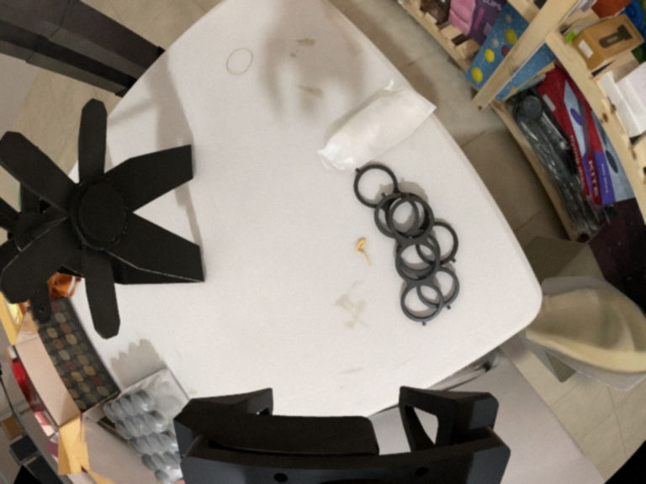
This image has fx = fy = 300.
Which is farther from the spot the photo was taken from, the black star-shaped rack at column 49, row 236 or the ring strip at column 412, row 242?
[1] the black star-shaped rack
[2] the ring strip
[2] the ring strip
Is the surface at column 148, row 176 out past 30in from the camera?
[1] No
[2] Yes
[1] No
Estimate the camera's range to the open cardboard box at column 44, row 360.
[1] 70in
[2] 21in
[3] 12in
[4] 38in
[2] 21in
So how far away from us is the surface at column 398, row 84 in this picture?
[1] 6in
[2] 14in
[2] 14in
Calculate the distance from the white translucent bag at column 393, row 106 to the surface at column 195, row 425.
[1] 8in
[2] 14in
[2] 14in
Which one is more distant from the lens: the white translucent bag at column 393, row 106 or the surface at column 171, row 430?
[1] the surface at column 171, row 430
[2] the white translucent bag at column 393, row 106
[1] the surface at column 171, row 430
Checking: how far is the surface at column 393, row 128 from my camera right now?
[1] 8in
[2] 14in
[2] 14in
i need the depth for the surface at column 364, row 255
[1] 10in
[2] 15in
[2] 15in
